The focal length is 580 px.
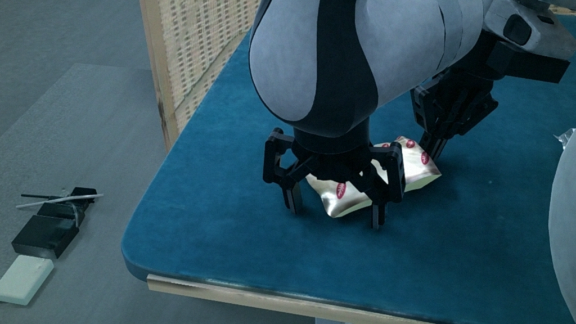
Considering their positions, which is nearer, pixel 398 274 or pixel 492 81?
pixel 398 274

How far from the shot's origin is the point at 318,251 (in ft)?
2.00

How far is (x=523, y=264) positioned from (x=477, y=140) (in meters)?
0.21

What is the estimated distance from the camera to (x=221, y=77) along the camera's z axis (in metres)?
0.89

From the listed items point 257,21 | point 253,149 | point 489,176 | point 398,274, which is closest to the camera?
point 257,21

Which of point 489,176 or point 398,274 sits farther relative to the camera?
point 489,176

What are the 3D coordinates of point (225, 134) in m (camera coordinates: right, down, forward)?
(-0.083, -0.037, 0.775)

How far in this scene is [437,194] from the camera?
672 millimetres

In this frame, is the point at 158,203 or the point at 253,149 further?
the point at 253,149

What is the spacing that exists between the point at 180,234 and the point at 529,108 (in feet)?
1.67

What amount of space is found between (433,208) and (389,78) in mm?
320

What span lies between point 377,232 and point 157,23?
0.65 metres

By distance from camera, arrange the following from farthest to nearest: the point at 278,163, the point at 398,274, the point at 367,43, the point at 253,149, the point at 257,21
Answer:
the point at 253,149 → the point at 278,163 → the point at 398,274 → the point at 257,21 → the point at 367,43

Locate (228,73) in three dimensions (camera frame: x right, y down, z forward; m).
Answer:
(-0.092, -0.138, 0.901)

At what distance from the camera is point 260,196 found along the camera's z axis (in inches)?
26.65

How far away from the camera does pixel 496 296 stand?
0.56 meters

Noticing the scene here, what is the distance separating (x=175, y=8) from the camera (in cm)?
110.0

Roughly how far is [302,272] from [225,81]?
39.2cm

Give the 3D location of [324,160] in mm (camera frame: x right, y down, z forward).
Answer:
(37, -2, 584)

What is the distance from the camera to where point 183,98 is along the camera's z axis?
1204 mm

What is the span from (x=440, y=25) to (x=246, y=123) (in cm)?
44.0

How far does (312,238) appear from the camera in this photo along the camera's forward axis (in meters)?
0.62

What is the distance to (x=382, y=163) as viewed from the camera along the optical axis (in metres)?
0.57
